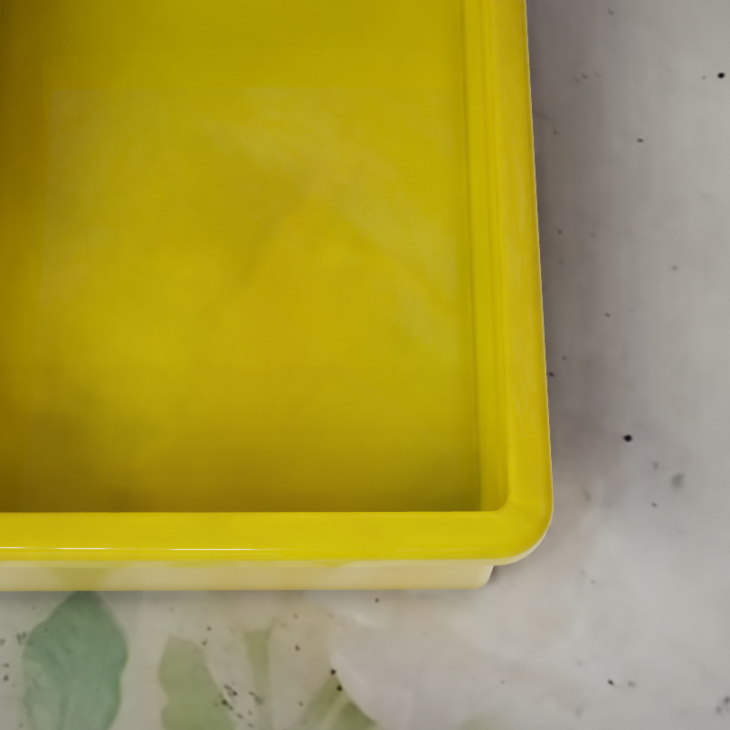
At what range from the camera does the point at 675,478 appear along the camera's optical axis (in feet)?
1.336

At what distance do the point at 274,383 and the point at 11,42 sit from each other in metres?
0.155

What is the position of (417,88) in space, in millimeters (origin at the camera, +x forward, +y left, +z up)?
(460, -17, 92)

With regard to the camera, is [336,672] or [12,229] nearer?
[336,672]

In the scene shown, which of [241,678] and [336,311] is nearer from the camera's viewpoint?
[241,678]

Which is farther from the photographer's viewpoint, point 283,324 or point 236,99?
point 236,99

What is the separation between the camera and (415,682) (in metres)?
0.383

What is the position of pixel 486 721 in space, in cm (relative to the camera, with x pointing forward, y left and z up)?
(37.9, -3.4, -10.0)

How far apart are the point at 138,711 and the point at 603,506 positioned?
147mm

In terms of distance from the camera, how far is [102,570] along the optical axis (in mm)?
369

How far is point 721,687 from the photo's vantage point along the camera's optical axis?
15.06 inches

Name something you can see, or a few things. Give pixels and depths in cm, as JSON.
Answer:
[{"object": "yellow bin", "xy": [237, 327], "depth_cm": 42.5}]

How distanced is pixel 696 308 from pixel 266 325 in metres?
0.134

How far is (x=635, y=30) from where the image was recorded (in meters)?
0.471

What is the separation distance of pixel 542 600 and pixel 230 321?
0.128m

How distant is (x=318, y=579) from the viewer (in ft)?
1.247

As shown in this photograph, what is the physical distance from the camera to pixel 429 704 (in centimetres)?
38.0

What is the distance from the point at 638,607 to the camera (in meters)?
0.392
